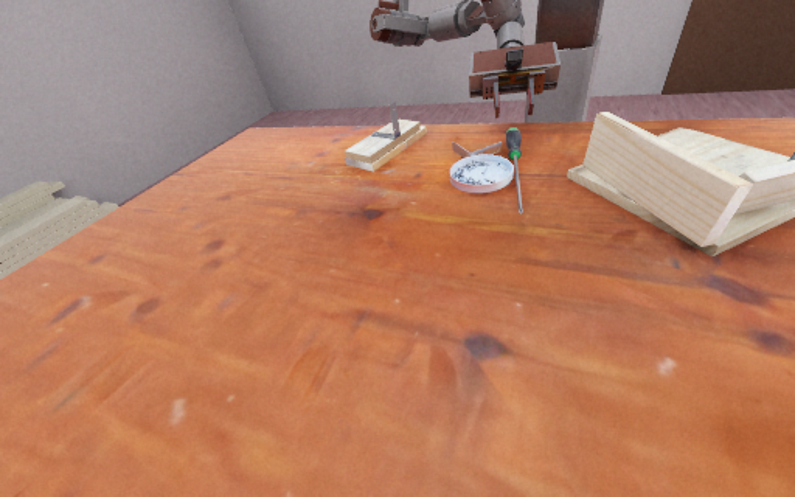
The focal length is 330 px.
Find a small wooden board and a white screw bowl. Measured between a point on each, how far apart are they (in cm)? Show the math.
Small wooden board: at (415, 135), depth ≈ 65.2 cm
White screw bowl: at (502, 182), depth ≈ 47.4 cm
Offset in the image plane ≈ 17.4 cm
Depth offset = 65.2 - 47.4 = 17.8 cm
Total distance = sqrt(offset in the image plane^2 + depth offset^2) = sqrt(17.4^2 + 17.8^2) = 24.9 cm
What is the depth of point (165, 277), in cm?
46.3
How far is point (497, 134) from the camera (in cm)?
62.2
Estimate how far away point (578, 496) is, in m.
0.21
